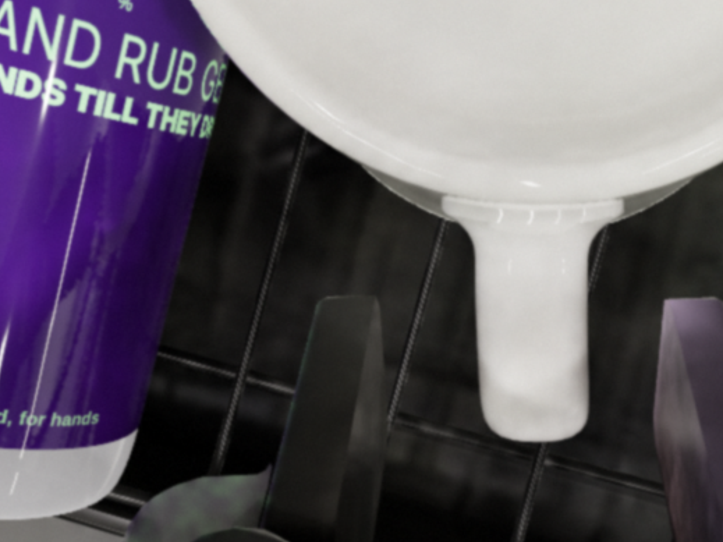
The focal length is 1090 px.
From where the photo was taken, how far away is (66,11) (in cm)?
14.3

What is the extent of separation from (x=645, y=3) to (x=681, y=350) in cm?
3.6

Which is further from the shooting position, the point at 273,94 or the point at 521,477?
the point at 521,477

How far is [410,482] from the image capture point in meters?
0.216

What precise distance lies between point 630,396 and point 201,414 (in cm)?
8.6

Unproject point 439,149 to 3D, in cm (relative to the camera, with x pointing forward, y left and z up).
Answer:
(9.8, -0.7, 1.1)

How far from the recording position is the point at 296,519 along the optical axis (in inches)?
3.75

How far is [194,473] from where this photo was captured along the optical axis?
21.1cm

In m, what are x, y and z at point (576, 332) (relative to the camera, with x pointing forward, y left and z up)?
(0.122, -0.024, -0.007)

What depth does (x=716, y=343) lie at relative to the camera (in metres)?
0.111

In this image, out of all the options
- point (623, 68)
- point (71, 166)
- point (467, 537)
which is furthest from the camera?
point (467, 537)

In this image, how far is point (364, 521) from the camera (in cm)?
11.4

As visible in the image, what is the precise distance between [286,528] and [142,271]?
7.2cm

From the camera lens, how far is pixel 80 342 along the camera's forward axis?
154mm

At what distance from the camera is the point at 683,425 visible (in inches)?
4.32

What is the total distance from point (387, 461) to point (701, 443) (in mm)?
122

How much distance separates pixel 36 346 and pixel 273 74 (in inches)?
2.69

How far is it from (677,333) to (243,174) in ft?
0.415

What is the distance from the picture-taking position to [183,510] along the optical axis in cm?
10.1

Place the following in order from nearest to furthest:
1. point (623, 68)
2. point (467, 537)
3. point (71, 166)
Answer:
point (623, 68), point (71, 166), point (467, 537)

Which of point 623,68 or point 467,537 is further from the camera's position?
point 467,537

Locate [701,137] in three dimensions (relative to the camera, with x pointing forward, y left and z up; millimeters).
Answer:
(94, -30, 12)
